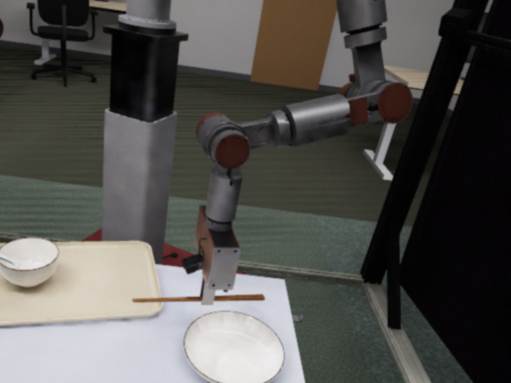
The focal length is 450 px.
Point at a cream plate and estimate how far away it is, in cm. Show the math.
Location: (222, 339)
Opposite edges: (184, 338), (283, 362)
Size in pixels = √((283 − 184)² + (362 − 338)²) = 102 px
Real size ≈ 18.2 cm
Distance from the camera = focal length × real size ÷ size in pixels = 450 × 18.2 ÷ 102 = 80.3 cm
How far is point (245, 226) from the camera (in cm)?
250.1
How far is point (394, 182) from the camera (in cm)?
191.5
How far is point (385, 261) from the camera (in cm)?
205.9
